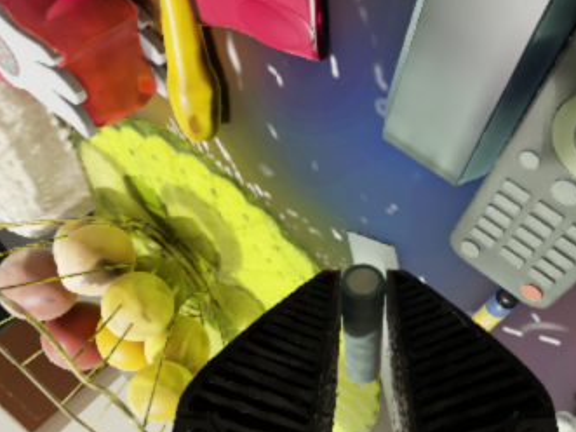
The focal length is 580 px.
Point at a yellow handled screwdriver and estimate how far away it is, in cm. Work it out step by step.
Pixel: (190, 79)
Edges: (165, 55), (206, 49)
Span in pixels = sqrt((206 - 165)**2 + (55 - 49)**2) = 41 px
True span ~ 1.9 cm
Depth = focal length * true span / span in pixels = 580 * 1.9 / 41 = 26.9 cm
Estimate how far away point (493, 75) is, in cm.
17.6
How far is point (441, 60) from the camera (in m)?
0.184
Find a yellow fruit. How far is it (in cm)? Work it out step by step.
Pixel: (138, 303)
Edges: (137, 271), (137, 340)
Span in pixels = 340 - 271 = 69 px
True span ~ 4.7 cm
Depth = focal length * true span / span in pixels = 580 * 4.7 / 69 = 39.5 cm
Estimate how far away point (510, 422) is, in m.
0.103
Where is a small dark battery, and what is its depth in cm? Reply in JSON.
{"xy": [369, 338], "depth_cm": 14.3}
